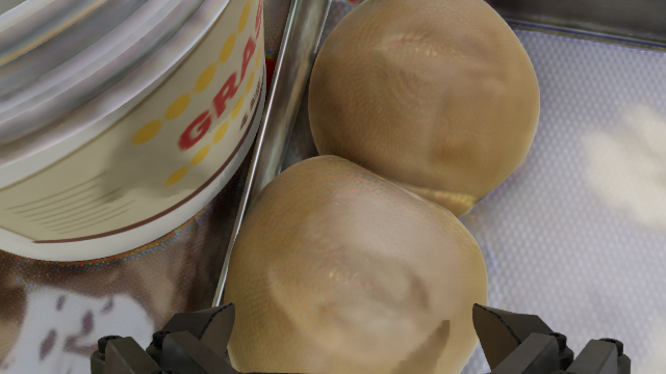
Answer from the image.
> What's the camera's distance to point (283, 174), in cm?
I'd say 27.9 cm.
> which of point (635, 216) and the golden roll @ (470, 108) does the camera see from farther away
Farther: point (635, 216)
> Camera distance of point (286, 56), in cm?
Approximately 30.0 cm.
